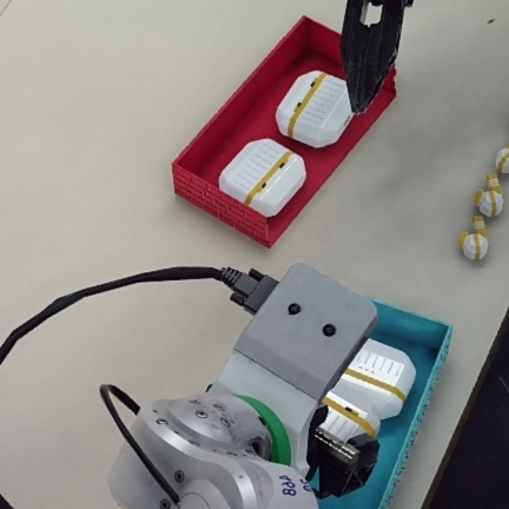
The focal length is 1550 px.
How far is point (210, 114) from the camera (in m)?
1.027
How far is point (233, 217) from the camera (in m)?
0.967
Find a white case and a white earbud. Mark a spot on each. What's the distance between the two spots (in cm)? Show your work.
White case: at (317, 100), depth: about 99.7 cm
White earbud: at (490, 202), depth: about 95.7 cm
Difference in the image plane: about 12.2 cm
Depth difference = 99.7 - 95.7 = 4.0 cm
Straight-line distance = sqrt(difference in the image plane^2 + depth difference^2) = sqrt(12.2^2 + 4.0^2) = 12.8 cm
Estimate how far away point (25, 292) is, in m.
0.965
